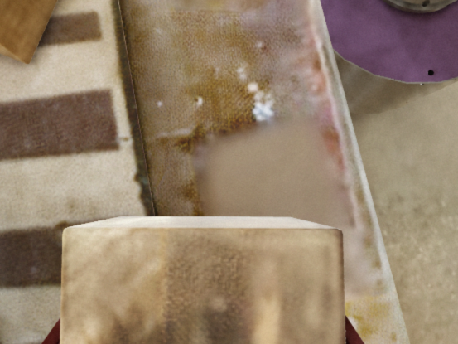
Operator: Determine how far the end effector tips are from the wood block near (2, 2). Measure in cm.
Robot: 19.9
